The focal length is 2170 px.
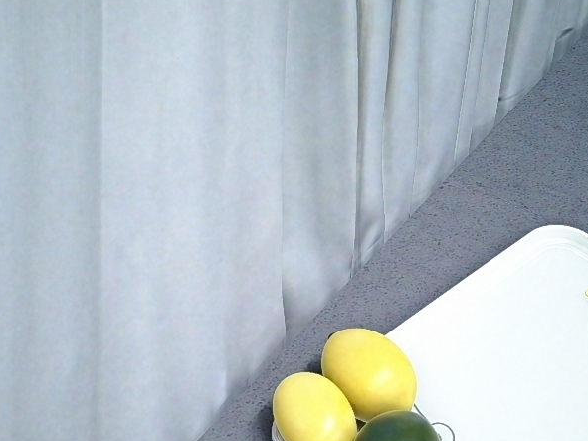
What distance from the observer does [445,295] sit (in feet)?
5.742

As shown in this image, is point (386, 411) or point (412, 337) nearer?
point (386, 411)

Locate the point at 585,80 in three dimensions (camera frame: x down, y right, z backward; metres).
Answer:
(-0.130, 0.271, -2.015)

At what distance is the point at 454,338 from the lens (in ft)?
5.676

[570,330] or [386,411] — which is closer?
[386,411]

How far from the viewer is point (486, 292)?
1.775 metres

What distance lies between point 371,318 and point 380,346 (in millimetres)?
123

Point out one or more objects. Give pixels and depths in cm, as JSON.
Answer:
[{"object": "yellow fruit", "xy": [313, 411], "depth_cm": 158.5}]

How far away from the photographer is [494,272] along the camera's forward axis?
5.868 feet

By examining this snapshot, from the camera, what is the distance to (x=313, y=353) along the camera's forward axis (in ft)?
5.616

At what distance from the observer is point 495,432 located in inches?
65.09

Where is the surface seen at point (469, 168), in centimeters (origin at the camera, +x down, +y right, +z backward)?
(-4.5, 15.4, -190.3)

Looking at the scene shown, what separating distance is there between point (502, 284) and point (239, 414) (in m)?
0.267

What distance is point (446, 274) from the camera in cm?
179.5

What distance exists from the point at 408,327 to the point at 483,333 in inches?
2.45

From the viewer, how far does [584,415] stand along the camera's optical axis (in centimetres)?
167.3

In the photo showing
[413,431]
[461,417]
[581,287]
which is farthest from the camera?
[581,287]

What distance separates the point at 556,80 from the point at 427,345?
0.395m
